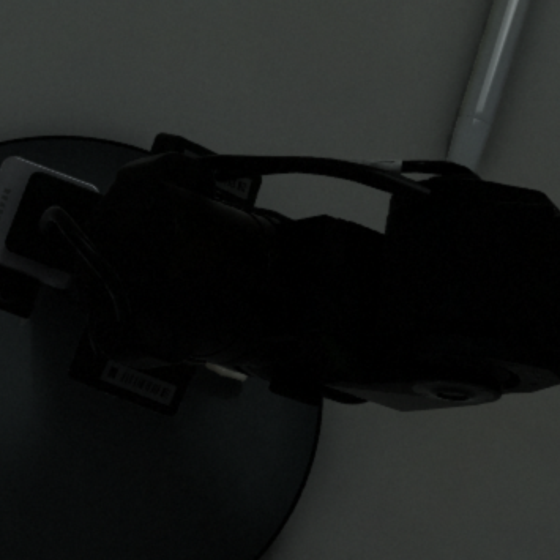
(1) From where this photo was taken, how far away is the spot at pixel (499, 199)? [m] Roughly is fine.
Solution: 1.0
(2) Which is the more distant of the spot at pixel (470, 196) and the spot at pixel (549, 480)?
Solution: spot at pixel (549, 480)
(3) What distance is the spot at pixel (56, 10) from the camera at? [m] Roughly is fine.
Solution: 1.3
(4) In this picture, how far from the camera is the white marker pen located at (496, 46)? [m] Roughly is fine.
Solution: 1.3
